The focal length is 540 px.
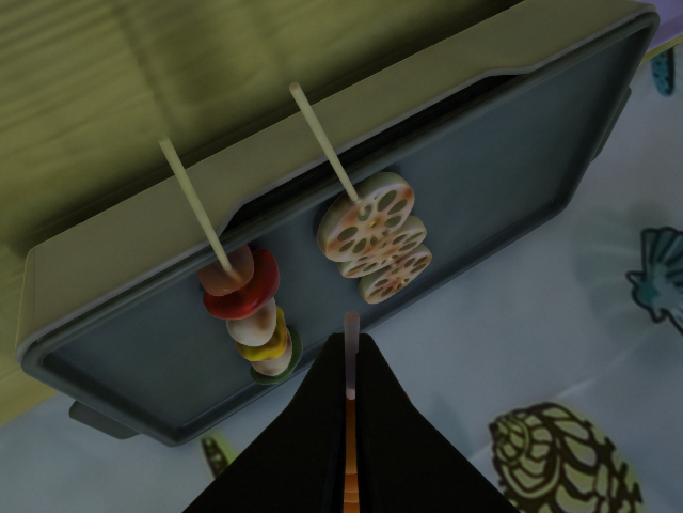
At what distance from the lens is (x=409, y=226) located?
298mm

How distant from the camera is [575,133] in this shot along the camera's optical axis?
14.56 inches

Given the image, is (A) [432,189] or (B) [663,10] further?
(B) [663,10]

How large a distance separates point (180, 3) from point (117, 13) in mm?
26

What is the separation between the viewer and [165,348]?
0.290 meters

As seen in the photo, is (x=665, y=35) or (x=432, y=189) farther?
(x=665, y=35)

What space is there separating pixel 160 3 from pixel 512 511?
0.739ft

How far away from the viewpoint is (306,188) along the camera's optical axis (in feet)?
0.832

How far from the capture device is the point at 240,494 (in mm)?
60

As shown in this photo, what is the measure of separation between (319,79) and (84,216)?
144 millimetres

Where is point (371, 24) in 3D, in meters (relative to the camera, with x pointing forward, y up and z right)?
(0.285, 0.124, 0.016)

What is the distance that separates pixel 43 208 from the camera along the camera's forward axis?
0.260 metres

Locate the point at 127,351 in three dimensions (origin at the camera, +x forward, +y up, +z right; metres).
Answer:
(0.271, -0.048, -0.108)

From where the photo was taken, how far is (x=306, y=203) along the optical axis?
242mm

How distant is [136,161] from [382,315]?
0.217 m

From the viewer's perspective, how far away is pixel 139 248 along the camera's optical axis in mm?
236

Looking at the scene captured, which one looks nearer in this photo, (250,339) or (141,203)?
(141,203)
